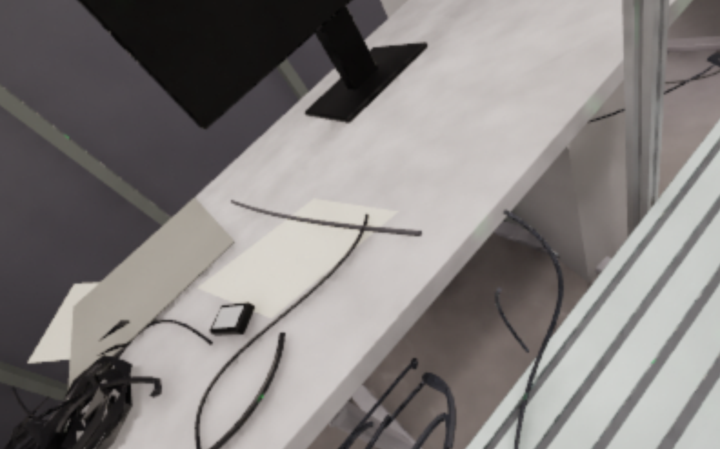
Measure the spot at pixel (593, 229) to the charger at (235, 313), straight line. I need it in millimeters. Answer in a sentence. The vector from the spot at pixel (593, 229) to the charger at (235, 313) has a length of 919 millimeters.
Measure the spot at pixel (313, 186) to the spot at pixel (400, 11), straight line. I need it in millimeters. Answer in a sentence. The vector from the spot at pixel (313, 186) to the spot at pixel (400, 11) has a length of 555 millimeters.
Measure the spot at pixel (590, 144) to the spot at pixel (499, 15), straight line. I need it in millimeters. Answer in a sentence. The vector from the spot at pixel (590, 144) to the spot at pixel (499, 15) has a length of 366 millimeters.
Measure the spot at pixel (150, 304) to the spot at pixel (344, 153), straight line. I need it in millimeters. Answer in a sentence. The vector from the spot at pixel (150, 304) to the spot at pixel (344, 153) has a length of 356 millimeters.
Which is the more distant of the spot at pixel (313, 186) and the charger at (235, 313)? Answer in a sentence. Checking the spot at pixel (313, 186) against the charger at (235, 313), the farther from the camera turns out to be the spot at pixel (313, 186).
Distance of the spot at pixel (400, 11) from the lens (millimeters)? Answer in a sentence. The spot at pixel (400, 11) sits 876 millimeters from the camera.
